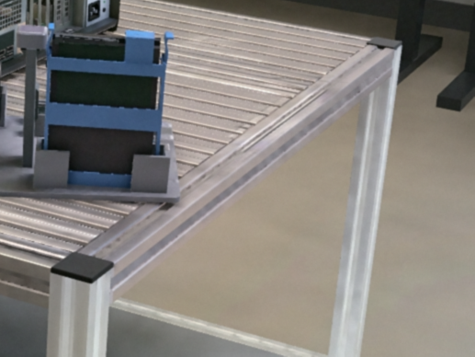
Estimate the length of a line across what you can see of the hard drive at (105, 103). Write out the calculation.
Physical span ≈ 15.1 cm
Endpoints: (99, 186), (110, 35)
Span in pixels = sqrt((110 - 99)^2 + (186 - 35)^2) = 151 px
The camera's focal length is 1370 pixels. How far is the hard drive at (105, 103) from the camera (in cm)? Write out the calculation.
Distance = focal length * physical span / span in pixels = 1370 * 15.1 / 151 = 137.0 cm
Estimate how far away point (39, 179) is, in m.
1.306
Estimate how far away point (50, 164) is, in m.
1.300
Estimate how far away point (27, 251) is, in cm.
120.3
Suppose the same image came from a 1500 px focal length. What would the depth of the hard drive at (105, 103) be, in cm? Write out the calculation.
Distance = focal length * physical span / span in pixels = 1500 * 15.1 / 151 = 150.0 cm
